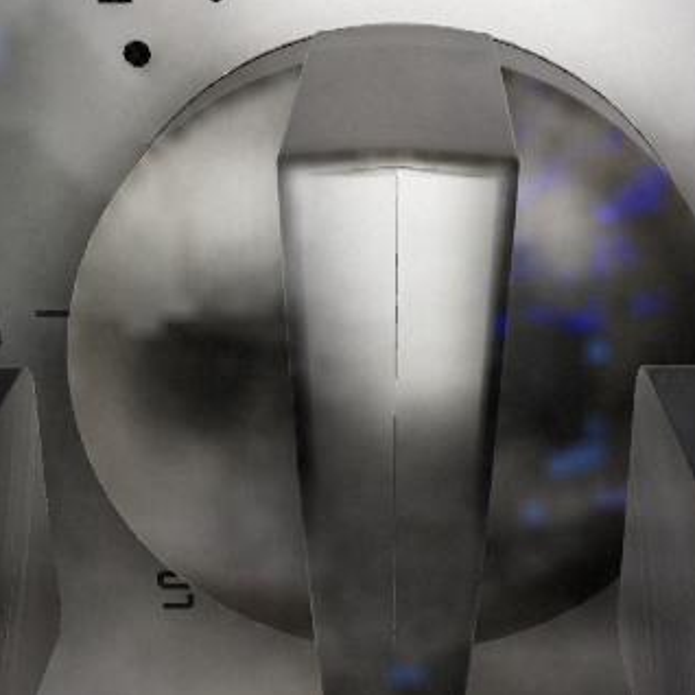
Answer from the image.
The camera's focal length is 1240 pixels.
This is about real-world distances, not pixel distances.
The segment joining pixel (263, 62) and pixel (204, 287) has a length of 18 mm.
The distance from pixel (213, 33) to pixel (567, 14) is 28 mm.
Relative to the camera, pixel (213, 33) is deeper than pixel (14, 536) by 21 mm.
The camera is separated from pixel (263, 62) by 91 mm.
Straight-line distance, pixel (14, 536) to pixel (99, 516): 40 mm.
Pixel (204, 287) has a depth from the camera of 88 mm.
